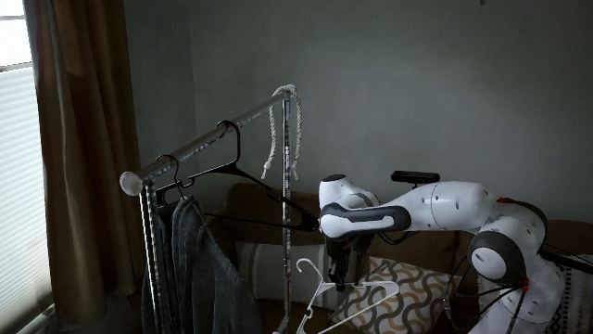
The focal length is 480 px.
How far does the white rope located at 291,89 lie from the point of view of this shot?
A. 3.9 meters
B. 1.9 meters
C. 1.4 meters
D. 2.7 meters
C
Distance, point 549,89 to the white clothes hanger located at 392,291?
A. 5.4 meters
B. 2.4 meters
C. 3.6 meters
D. 1.6 meters
D
Estimate the depth separation of point 393,166 relative to the white clothes hanger located at 392,291.
A. 0.7 meters
B. 1.3 meters
B
